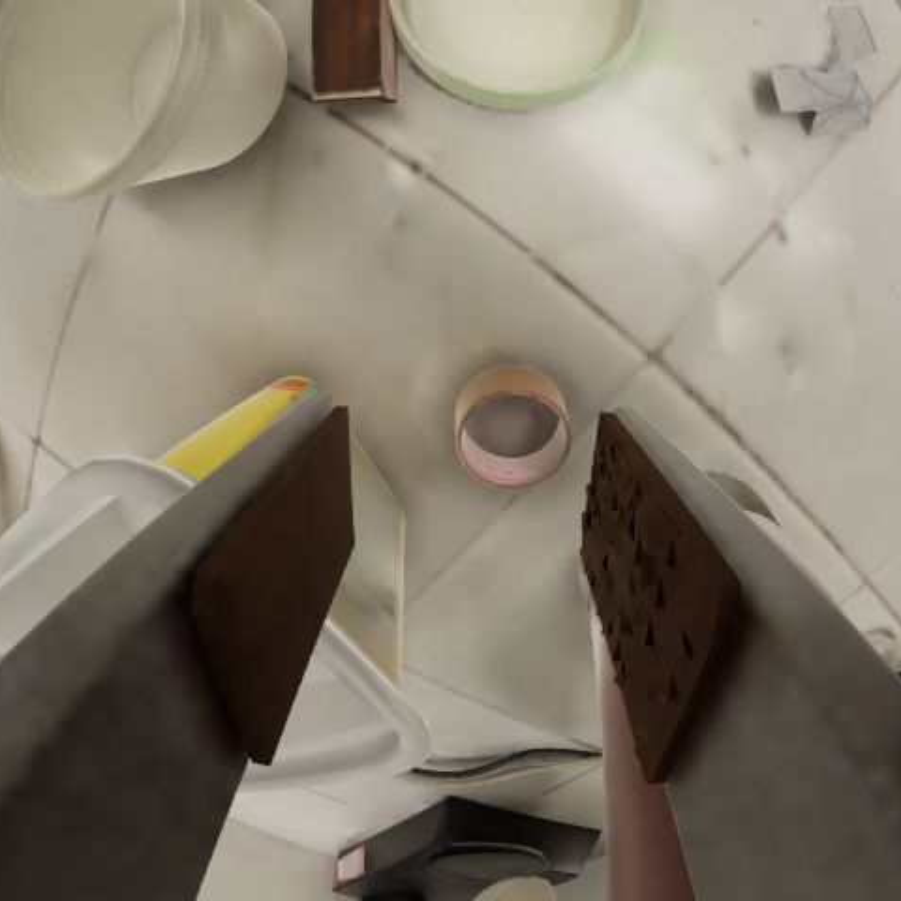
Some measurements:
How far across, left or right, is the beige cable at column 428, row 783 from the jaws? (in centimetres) 2 to the left
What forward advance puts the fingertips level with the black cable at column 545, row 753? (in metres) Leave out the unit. 0.10
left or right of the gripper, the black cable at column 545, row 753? right
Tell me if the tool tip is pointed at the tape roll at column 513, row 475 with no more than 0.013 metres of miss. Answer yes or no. No
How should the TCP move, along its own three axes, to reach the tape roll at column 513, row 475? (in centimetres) 1 to the right / 3 down / 6 forward
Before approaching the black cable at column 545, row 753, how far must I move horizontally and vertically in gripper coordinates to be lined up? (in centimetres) 4 to the right / 20 down
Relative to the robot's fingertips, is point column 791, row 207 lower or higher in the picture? Higher
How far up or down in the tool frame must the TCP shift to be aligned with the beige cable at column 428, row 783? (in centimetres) 21 down
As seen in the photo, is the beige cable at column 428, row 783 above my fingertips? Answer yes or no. No
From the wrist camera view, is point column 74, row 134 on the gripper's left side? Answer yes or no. Yes
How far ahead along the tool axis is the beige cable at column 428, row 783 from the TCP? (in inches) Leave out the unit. 3
